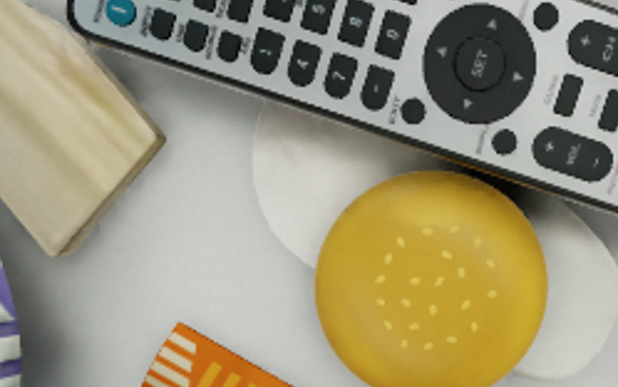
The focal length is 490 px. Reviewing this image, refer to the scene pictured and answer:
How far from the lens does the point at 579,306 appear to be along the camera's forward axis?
140 mm

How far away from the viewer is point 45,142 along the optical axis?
0.171 m

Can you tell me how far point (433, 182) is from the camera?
138 mm

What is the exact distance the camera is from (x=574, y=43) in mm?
121

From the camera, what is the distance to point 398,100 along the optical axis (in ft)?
0.432

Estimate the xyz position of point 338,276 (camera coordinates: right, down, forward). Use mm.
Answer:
(10, 24, 142)

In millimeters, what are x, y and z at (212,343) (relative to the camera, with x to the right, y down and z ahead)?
(-30, 50, 168)

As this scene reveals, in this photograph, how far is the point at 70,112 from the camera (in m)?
0.170

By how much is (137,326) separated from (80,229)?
0.115ft

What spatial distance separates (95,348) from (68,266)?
0.028 m

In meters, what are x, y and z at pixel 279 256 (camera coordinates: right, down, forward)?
(-0.008, 0.021, 0.165)

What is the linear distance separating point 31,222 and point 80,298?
0.028 m

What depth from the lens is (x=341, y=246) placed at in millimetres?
143

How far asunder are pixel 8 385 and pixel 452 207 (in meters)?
0.127

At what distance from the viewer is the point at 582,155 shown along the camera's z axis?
119 mm

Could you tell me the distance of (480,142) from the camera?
0.414ft
